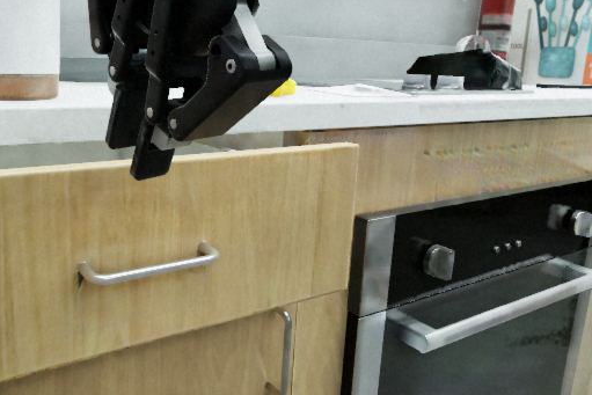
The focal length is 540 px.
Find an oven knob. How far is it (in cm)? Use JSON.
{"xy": [437, 263], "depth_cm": 69.5}
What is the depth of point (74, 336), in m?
0.404
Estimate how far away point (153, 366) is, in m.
0.543
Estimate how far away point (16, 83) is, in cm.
45.7
